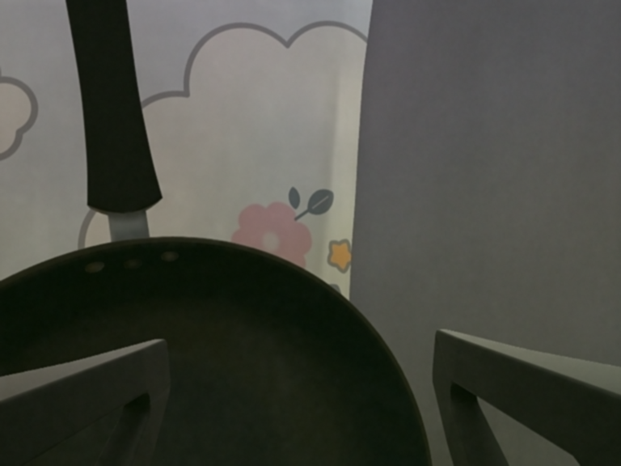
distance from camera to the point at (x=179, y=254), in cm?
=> 26.4cm
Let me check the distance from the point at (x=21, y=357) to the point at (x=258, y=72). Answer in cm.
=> 39.1cm
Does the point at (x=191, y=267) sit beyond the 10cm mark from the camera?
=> yes
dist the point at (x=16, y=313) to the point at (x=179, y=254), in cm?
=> 8.5cm
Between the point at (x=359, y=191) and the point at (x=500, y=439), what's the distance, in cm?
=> 31.2cm
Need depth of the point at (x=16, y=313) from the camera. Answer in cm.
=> 24.2cm
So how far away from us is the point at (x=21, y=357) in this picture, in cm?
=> 26.5cm
